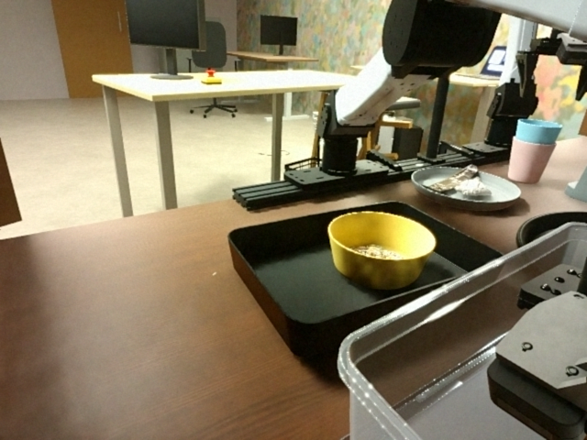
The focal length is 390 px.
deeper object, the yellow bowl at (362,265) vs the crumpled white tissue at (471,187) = crumpled white tissue
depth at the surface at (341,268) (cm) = 43.8
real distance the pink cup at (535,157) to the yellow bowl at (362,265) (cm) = 55.9
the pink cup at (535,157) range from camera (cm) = 76.3
